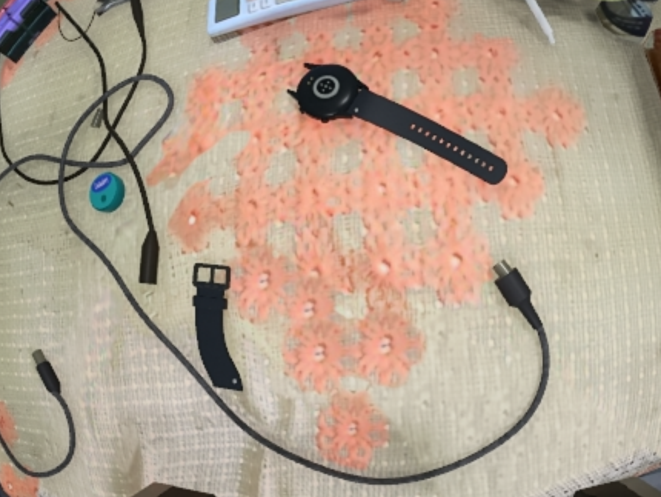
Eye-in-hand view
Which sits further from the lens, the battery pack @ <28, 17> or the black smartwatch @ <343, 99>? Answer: The battery pack, I'd say.
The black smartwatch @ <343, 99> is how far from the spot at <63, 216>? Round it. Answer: About 0.25 m apart.
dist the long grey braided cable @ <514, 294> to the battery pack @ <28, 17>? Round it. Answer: Close to 0.54 m.
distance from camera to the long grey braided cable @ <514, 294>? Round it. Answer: That's 0.24 m.
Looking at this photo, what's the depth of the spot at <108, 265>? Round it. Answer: 0.30 m or so.
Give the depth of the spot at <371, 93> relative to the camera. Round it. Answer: Its depth is about 0.28 m.
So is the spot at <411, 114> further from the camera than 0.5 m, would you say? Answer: no
